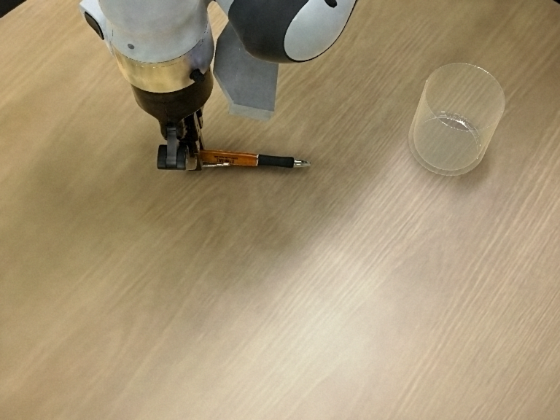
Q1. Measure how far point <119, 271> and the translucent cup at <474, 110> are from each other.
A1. Close to 0.40 m.

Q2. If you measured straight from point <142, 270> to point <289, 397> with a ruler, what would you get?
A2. About 0.19 m, straight-line.

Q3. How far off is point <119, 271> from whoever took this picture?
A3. 1.39 m.

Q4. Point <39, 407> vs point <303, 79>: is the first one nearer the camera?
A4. yes

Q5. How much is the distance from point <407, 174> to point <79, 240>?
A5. I'd say 0.34 m.

